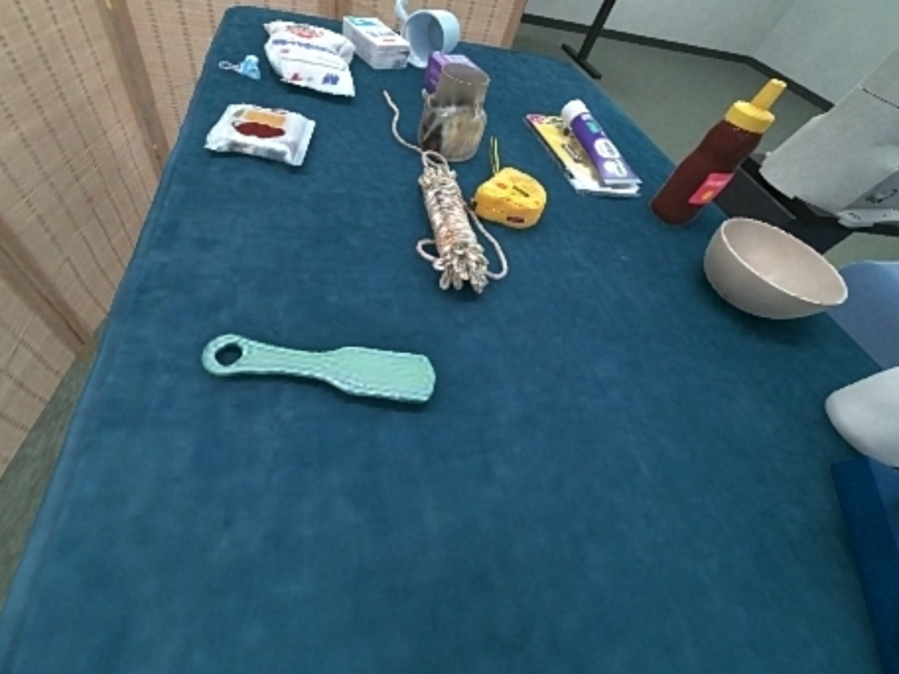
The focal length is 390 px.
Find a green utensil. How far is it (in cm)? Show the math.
Pixel: (413, 385)
Endpoints: (203, 351), (435, 381)
Apparent size = √((435 - 203)² + (381 - 351)²) = 234 px
Actual size ≈ 16.0 cm
Distance = focal length × actual size / apparent size = 390 × 16.0 / 234 = 26.7 cm
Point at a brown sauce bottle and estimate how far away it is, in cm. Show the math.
Pixel: (683, 205)
Endpoints: (688, 155), (723, 187)
Apparent size = √((723 - 688)² + (187 - 155)²) = 47 px
Actual size ≈ 5.5 cm
Distance = focal length × actual size / apparent size = 390 × 5.5 / 47 = 45.6 cm
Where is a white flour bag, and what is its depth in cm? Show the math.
Pixel: (312, 64)
Endpoints: (266, 52), (350, 62)
Apparent size = √((350 - 266)² + (62 - 52)²) = 85 px
Actual size ≈ 12.0 cm
Distance = focal length × actual size / apparent size = 390 × 12.0 / 85 = 55.1 cm
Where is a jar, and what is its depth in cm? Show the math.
Pixel: (460, 97)
Endpoints: (448, 161), (459, 63)
Apparent size = √((459 - 448)² + (161 - 63)²) = 99 px
Actual size ≈ 11.4 cm
Distance = focal length × actual size / apparent size = 390 × 11.4 / 99 = 44.9 cm
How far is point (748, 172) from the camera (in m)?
0.658
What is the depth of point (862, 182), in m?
0.543
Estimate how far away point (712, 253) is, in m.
0.404
